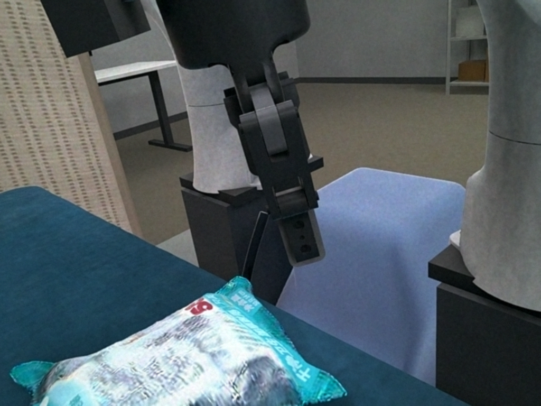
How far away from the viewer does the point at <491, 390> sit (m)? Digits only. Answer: 0.443
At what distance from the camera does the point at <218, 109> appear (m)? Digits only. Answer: 0.689
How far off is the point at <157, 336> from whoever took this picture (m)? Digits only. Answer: 0.364
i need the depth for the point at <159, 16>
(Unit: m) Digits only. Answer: 0.661
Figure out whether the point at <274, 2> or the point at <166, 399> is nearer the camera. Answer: point at <274, 2>
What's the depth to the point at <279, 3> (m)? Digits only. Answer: 0.208
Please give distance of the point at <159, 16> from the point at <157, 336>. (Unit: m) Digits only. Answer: 0.491
